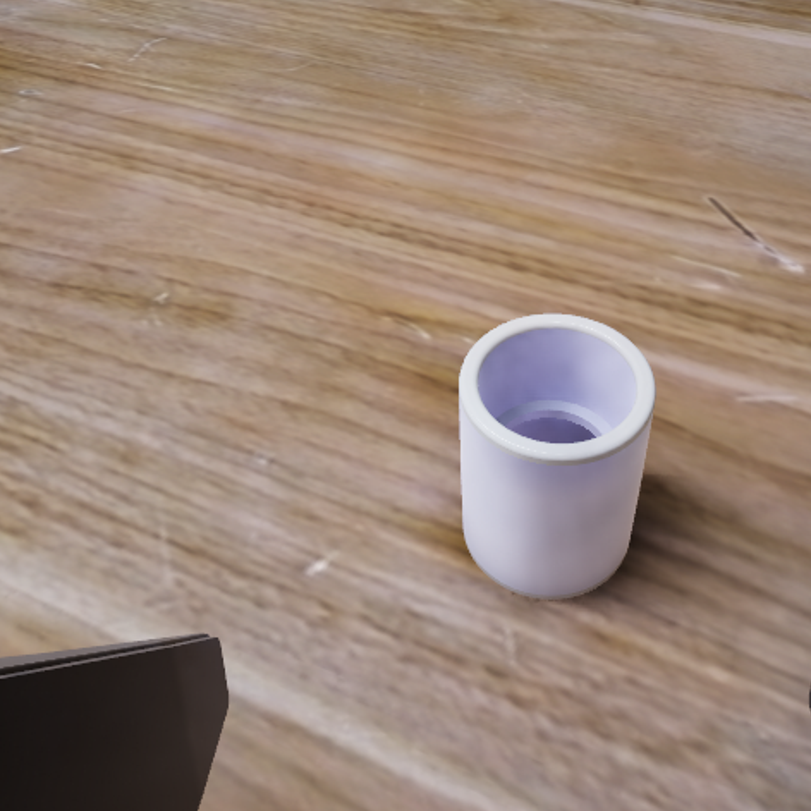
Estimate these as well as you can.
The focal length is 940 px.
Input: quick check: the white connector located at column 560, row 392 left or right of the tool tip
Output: right
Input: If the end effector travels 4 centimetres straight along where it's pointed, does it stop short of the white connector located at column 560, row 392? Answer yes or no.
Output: yes
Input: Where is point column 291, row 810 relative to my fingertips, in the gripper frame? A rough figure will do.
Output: 4 centimetres left; 5 centimetres down; 1 centimetre forward
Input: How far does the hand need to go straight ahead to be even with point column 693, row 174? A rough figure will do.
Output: around 18 centimetres
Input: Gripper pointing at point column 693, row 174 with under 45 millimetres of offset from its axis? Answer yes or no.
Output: no
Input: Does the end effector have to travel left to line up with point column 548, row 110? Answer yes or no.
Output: no
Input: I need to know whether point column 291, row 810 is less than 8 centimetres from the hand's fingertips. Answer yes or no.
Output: yes
